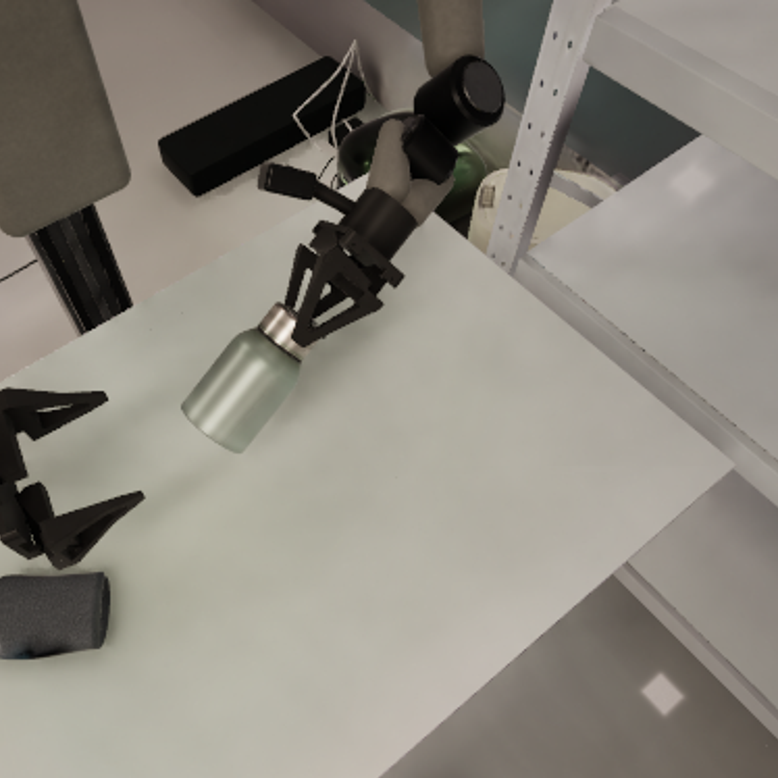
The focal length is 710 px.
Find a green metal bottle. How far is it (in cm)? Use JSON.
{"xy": [254, 381], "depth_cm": 61.0}
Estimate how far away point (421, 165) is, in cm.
62.4
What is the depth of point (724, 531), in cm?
133.2
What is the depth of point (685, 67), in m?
0.70
